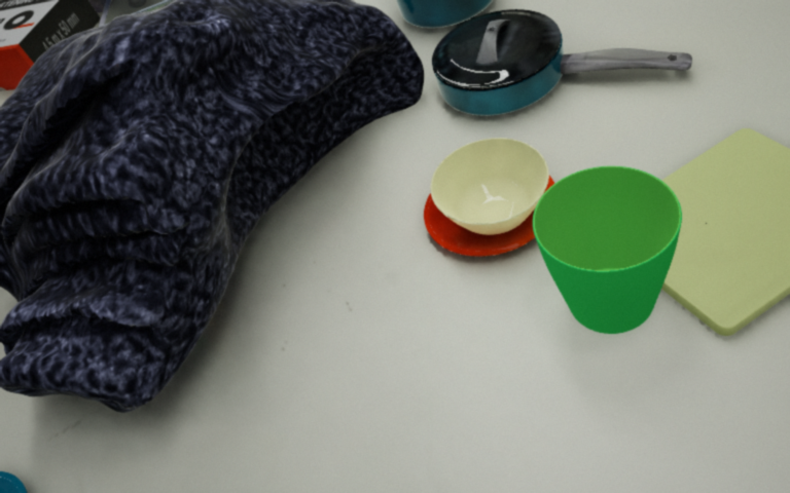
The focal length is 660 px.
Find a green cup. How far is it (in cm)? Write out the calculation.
Location: (627, 228)
Edge pixels: (575, 318), (625, 167)
Size in pixels = sqrt((625 - 575)^2 + (318 - 167)^2) = 159 px
Actual size: about 9.3 cm
Depth = focal length * actual size / size in pixels = 660 * 9.3 / 159 = 38.6 cm
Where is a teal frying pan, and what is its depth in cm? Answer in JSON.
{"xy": [513, 93], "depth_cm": 54.1}
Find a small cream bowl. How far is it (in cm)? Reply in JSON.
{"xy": [503, 197], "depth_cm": 49.2}
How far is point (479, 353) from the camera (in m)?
0.418
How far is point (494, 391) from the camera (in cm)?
39.8
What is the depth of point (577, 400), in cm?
38.0
